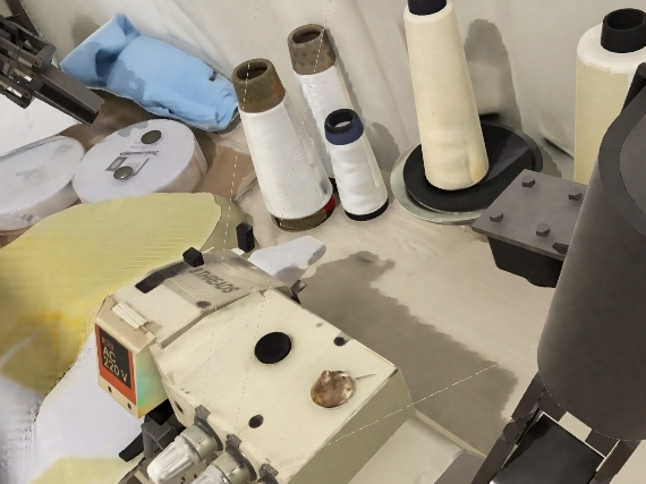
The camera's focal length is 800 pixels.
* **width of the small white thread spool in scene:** 45 millimeters
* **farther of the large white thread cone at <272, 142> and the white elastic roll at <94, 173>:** The white elastic roll
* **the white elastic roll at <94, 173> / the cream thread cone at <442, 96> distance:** 522 millimeters
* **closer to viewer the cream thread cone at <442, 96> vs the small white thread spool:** The cream thread cone
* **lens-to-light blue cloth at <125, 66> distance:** 1084 millimeters
